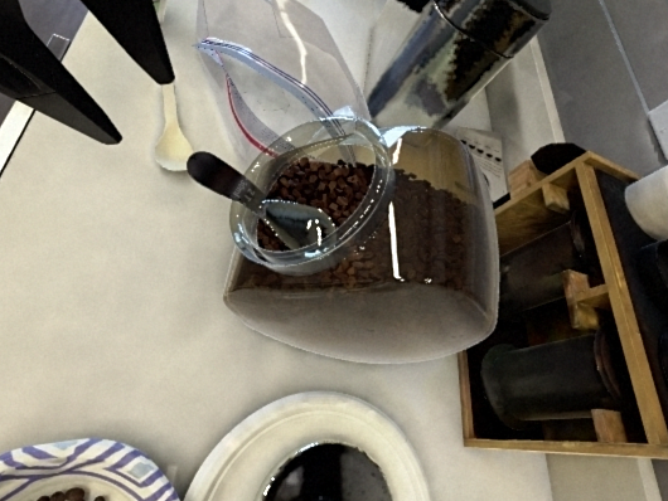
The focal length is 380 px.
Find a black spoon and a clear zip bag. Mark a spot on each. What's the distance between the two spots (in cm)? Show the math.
Black spoon: pixel (311, 222), depth ≈ 30.8 cm
Clear zip bag: pixel (324, 84), depth ≈ 37.9 cm
Difference in the image plane ≈ 14.4 cm
Depth difference = 37.9 − 30.8 = 7.1 cm
Total distance = √(difference in the image plane² + depth difference²) = √(14.4² + 7.1²) = 16.1 cm
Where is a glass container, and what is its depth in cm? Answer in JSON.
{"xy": [395, 309], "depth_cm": 24.1}
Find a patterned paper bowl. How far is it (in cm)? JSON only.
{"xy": [134, 485], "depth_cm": 25.7}
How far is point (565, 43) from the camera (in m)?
0.59
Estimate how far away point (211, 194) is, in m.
0.39
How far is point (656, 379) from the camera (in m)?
0.28
